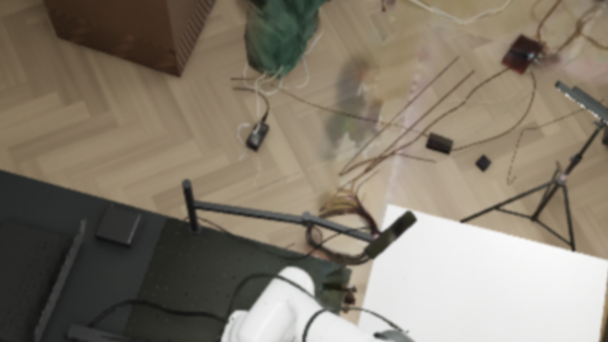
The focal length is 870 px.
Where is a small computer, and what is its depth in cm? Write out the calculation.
Location: (110, 226)
Endpoints: (99, 221), (138, 232)
Span in the image = sqrt((138 - 99)**2 + (232 - 221)**2) = 41 px
Real span ~ 12.3 cm
Distance from the camera = focal length * real span / span in the image = 870 * 12.3 / 41 = 261.0 cm
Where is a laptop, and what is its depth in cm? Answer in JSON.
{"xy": [41, 267], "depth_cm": 258.8}
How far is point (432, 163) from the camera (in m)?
3.91
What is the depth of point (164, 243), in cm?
266.7
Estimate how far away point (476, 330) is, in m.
2.88
